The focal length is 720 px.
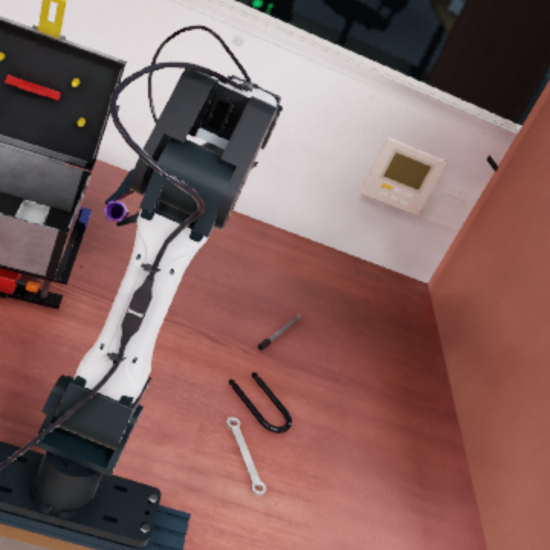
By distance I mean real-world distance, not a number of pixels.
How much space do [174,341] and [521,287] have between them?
21.55 inches

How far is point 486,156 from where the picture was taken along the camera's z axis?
1.369m

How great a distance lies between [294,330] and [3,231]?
491mm

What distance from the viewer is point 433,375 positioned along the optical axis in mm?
1276

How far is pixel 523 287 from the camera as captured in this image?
3.685ft

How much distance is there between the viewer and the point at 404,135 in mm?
1359

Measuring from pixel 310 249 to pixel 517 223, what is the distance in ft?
1.408

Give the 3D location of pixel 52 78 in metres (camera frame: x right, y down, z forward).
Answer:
(-0.320, -0.285, 1.055)

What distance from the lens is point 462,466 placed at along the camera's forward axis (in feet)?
3.650

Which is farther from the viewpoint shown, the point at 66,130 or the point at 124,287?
the point at 66,130

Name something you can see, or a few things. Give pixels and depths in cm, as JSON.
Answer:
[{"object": "toolbox", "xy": [45, 89], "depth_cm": 105.0}]

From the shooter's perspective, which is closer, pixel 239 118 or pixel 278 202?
pixel 239 118

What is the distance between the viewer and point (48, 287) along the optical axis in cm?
104.9

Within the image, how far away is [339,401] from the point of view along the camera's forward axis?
1131mm

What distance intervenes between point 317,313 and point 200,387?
318mm

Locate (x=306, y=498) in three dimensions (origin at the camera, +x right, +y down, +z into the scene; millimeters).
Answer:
(42, 286, 956)

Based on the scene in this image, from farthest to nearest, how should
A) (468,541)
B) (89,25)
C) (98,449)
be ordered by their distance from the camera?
(89,25) → (468,541) → (98,449)

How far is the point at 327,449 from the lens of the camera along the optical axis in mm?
1038
